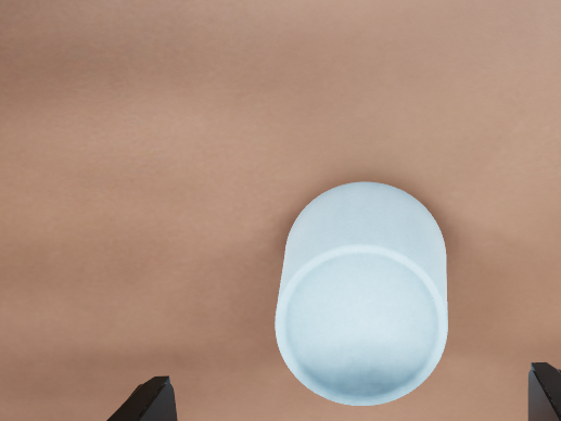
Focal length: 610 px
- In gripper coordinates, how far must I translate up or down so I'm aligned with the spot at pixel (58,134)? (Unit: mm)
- The up/down offset of the spot at pixel (58,134) from the tool axis, in the end effector's frame, is 58 millimeters up.
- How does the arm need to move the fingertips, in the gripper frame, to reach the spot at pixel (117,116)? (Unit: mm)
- My fingers reach the spot at pixel (117,116) once I move 111 millimeters left, 66 millimeters up and 123 millimeters forward.
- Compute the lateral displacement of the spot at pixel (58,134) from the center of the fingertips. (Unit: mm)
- With respect to the gripper tips, the lateral displacement of the spot at pixel (58,134) is 139 millimeters left.
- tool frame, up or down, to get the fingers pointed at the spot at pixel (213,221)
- To aim directly at the spot at pixel (213,221), the end effector must shift, in its own frame, up.
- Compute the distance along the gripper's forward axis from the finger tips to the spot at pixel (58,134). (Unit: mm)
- The along-axis distance from the fingertips to the spot at pixel (58,134) works out to 123 millimeters.
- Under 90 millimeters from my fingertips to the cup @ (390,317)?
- Yes
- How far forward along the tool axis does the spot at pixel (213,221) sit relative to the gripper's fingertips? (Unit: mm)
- Depth-wise, along the approach, the spot at pixel (213,221) lies in front of the fingers by 124 millimeters.
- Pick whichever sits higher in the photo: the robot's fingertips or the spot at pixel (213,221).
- The spot at pixel (213,221) is higher in the photo.
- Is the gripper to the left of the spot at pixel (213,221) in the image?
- No
